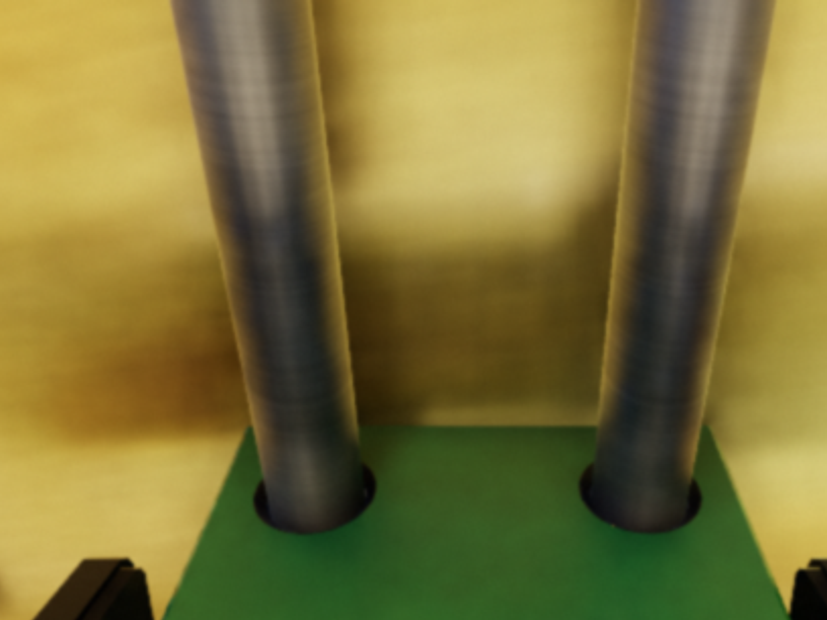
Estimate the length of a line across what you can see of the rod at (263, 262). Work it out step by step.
Physical size ~ 1.4 cm
Edges: (223, 270), (338, 248)
Size in the image = sqrt((338 - 223)**2 + (270 - 248)**2) = 117 px
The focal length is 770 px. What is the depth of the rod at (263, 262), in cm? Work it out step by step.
Depth = focal length * physical size / size in the image = 770 * 1.4 / 117 = 9.2 cm
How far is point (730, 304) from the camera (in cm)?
11.8
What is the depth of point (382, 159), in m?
0.106
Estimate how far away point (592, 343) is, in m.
0.122
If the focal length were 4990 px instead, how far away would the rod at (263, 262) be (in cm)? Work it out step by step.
Depth = focal length * physical size / size in the image = 4990 * 1.4 / 117 = 59.7 cm
